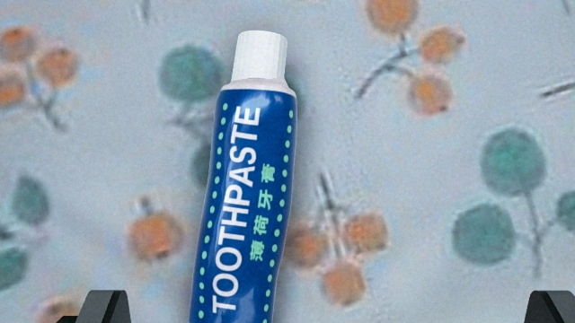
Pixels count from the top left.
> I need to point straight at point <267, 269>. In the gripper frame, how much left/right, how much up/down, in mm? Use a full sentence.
To center point <267, 269> on the tool axis, the gripper moves 17 mm left and 73 mm down.
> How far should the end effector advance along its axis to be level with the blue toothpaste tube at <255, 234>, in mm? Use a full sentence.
Only counting the approach direction, the blue toothpaste tube at <255, 234> is forward of the fingertip plane by 116 mm.
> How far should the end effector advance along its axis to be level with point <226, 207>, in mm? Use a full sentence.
Only counting the approach direction, point <226, 207> is forward of the fingertip plane by 122 mm.
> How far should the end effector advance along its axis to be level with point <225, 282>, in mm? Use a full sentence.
Only counting the approach direction, point <225, 282> is forward of the fingertip plane by 104 mm.
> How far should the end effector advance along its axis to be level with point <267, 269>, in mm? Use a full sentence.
Only counting the approach direction, point <267, 269> is forward of the fingertip plane by 110 mm.
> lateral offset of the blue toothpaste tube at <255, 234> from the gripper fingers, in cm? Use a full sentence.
The side-to-side move that centers the gripper on the blue toothpaste tube at <255, 234> is 2.2 cm left.
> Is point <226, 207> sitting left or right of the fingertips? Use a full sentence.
Horizontally, point <226, 207> is offset from the gripper to the left.
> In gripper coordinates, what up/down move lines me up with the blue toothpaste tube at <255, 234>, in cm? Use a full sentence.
The up/down move of the end effector in its own frame that lines it up with the blue toothpaste tube at <255, 234> is 5.9 cm down.
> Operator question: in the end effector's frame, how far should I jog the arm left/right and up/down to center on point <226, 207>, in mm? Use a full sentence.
The sideways and vertical offset from the gripper's axis to point <226, 207> is 35 mm left and 49 mm down.
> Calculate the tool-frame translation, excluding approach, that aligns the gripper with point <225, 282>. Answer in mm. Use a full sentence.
The sideways and vertical offset from the gripper's axis to point <225, 282> is 35 mm left and 75 mm down.
